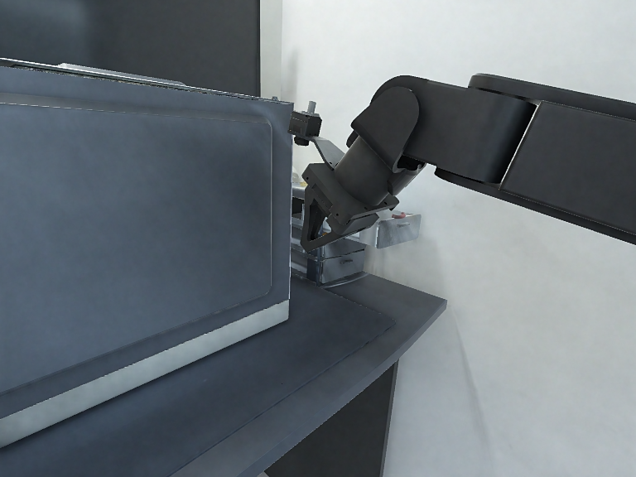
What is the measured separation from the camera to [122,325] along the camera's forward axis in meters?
0.30

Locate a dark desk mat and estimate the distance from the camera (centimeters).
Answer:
(152, 411), 30.5 centimeters

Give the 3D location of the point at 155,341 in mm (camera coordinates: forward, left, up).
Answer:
(335, 162, -102)

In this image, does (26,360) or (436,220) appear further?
(436,220)

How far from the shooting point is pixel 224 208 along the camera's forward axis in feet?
1.16

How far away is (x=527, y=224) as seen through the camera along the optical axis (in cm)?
49.1

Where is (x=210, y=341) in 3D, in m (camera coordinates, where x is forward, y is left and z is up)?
(0.383, 0.122, -0.117)

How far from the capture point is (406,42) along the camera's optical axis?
0.57 meters

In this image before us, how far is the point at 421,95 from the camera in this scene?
0.25m

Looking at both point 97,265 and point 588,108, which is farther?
point 97,265

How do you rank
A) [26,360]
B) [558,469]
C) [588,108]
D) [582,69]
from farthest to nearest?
[558,469] → [582,69] → [26,360] → [588,108]

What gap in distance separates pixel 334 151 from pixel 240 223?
0.419 feet

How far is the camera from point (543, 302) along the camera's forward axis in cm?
49.4

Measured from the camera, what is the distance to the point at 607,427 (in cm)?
46.5

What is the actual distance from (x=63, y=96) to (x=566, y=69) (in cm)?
55.1

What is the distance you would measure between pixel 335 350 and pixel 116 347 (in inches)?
9.22

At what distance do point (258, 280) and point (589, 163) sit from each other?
0.33 metres

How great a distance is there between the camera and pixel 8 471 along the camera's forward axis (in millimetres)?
245
